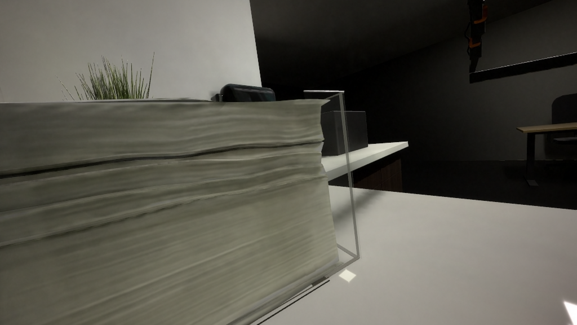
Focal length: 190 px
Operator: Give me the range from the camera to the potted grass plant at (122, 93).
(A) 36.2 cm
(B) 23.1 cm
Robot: A
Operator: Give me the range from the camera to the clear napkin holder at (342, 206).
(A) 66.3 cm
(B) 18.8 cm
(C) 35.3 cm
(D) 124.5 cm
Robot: B
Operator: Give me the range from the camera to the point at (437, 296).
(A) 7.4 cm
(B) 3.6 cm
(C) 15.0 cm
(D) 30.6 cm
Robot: C
